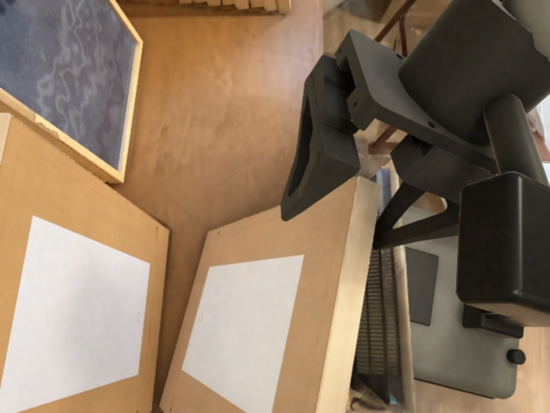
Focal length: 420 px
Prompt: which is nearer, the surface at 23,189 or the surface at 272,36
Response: surface at 23,189

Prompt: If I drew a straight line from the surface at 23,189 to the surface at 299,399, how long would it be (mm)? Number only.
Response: 202

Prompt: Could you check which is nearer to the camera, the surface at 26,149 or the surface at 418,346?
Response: surface at 26,149

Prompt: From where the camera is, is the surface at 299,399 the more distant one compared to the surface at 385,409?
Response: No

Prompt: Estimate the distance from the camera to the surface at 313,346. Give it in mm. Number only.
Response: 250

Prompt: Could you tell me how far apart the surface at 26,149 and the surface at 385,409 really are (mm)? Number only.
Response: 771

